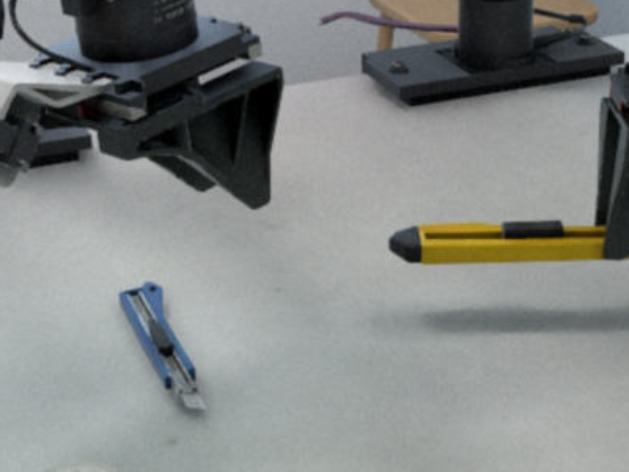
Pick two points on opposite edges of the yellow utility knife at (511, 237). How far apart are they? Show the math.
Physical span ≈ 2.3 cm
Endpoints: (511, 222), (512, 262)
Apparent span = √((512 - 511)² + (262 - 222)²) = 40 px
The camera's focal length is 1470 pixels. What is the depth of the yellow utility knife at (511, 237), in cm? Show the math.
Distance = focal length · physical span / apparent span = 1470 · 2.3 / 40 = 84.5 cm
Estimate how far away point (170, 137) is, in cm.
68.3
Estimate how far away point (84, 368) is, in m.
0.819
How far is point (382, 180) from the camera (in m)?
1.055
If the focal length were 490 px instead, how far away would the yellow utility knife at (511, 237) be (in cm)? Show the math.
Distance = focal length · physical span / apparent span = 490 · 2.3 / 40 = 28.2 cm
